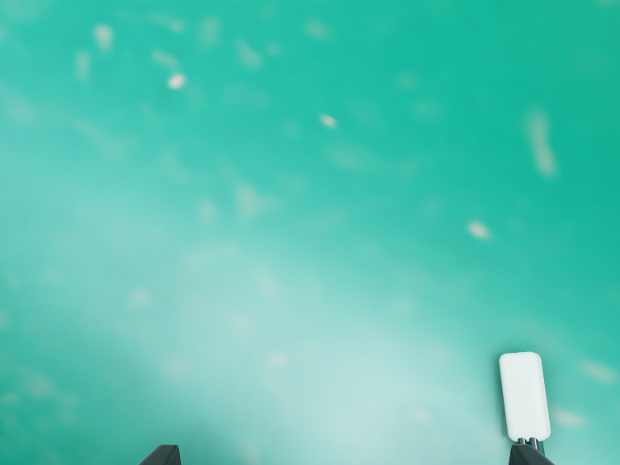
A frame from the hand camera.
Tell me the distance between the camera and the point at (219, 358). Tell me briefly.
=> 159 mm.
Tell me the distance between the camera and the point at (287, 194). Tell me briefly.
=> 168 mm.
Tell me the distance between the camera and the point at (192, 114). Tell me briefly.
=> 175 mm.
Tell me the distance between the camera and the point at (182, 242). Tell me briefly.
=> 167 mm.
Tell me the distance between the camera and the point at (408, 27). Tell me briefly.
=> 178 mm.
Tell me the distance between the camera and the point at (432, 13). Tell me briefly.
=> 179 mm.
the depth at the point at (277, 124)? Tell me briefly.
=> Approximately 173 mm.
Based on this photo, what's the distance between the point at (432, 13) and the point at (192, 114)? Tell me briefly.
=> I'd say 69 mm.
